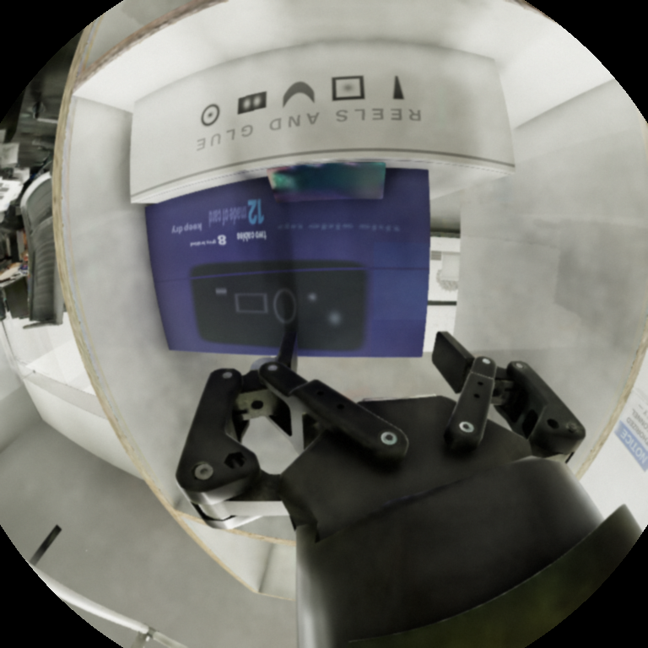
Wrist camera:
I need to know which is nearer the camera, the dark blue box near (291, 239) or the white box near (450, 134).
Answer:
The nearer one is the white box.
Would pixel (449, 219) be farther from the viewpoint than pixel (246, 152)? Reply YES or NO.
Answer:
YES.
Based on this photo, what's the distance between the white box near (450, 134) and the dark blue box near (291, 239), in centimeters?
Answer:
Around 9.7 centimeters.
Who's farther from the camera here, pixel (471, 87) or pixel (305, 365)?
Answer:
Pixel (305, 365) is deeper.
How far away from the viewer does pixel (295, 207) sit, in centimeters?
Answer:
Depth: 12.7 centimeters.
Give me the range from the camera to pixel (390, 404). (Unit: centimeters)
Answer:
It's roughly 8.8 centimeters from the lens.
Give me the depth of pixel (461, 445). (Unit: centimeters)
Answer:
I'd estimate 6.3 centimeters.
